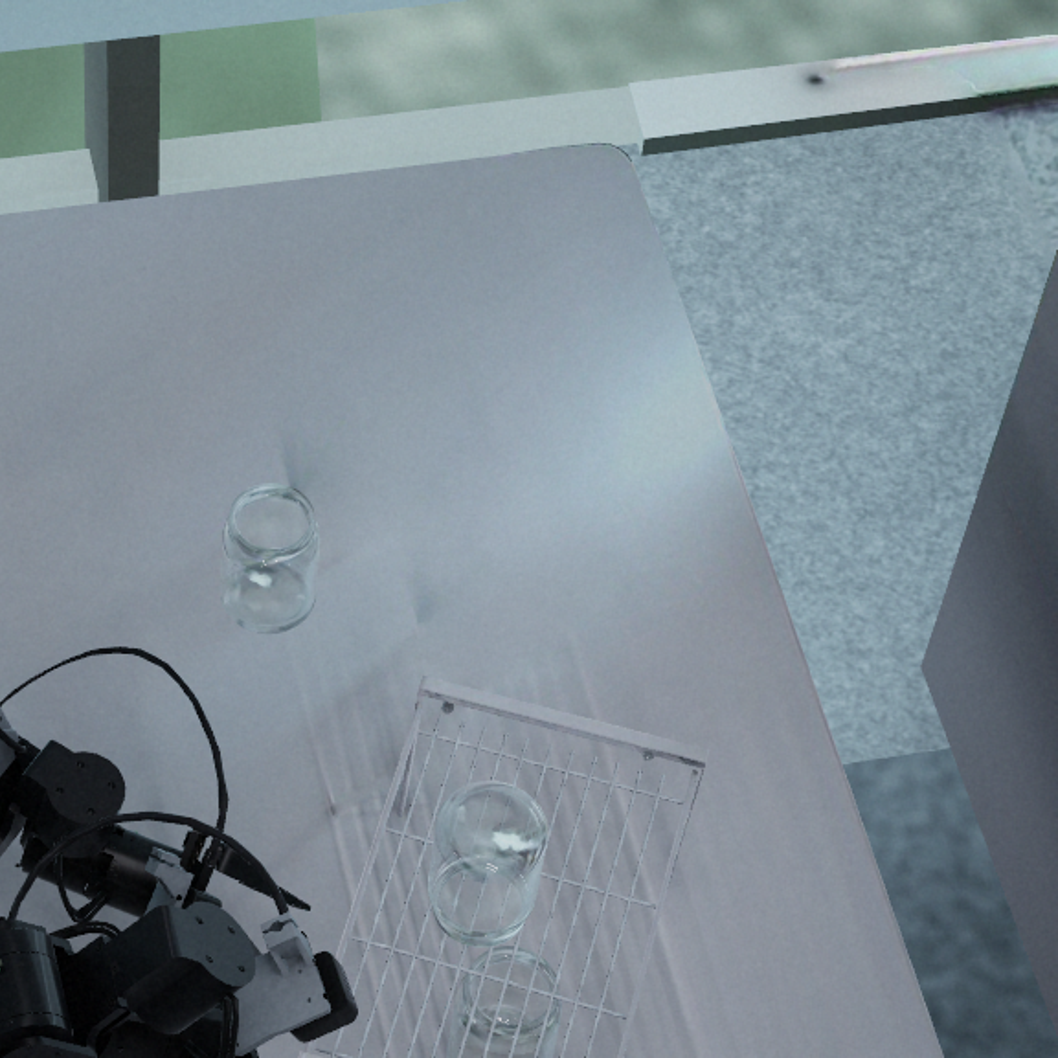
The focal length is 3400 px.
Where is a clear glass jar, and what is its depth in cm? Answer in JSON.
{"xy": [270, 533], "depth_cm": 276.7}
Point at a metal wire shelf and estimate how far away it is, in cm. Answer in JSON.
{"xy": [487, 704], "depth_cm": 251.3}
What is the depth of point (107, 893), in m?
2.46
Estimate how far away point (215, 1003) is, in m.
1.98
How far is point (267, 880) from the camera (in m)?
2.10
